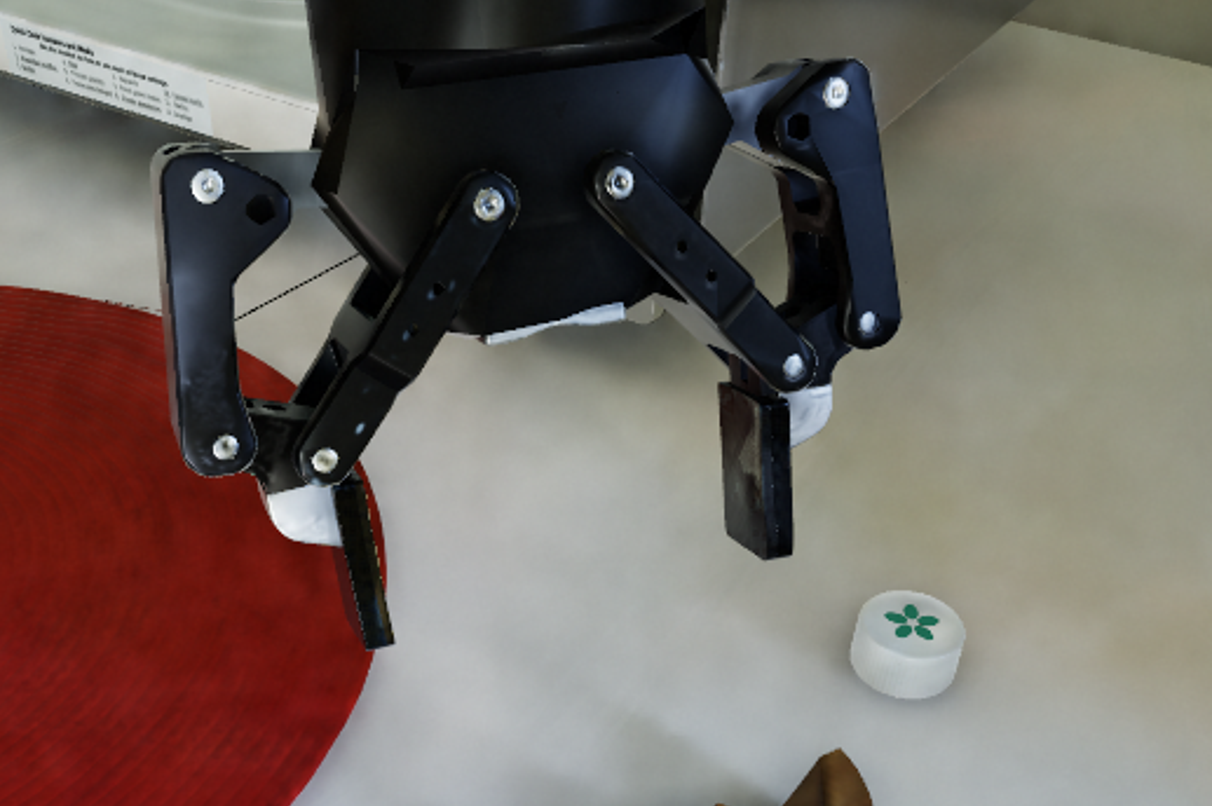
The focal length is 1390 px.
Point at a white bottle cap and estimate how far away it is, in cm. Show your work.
Position in the image: (927, 640)
Edge pixels: (856, 630), (958, 659)
Size in pixels = √((958 - 856)² + (659 - 630)²) = 106 px
Real size ≈ 2.9 cm
Distance from the camera = focal length × real size / size in pixels = 1390 × 2.9 / 106 = 38.0 cm
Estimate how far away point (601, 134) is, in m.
0.265
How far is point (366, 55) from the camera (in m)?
0.247
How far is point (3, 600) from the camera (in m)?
0.407
